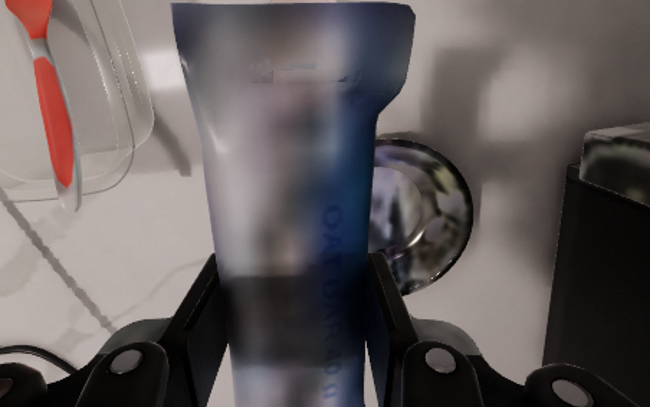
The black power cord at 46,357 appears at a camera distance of 32.4 cm.
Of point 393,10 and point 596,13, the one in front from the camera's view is point 393,10.
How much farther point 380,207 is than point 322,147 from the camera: 19.6 cm.
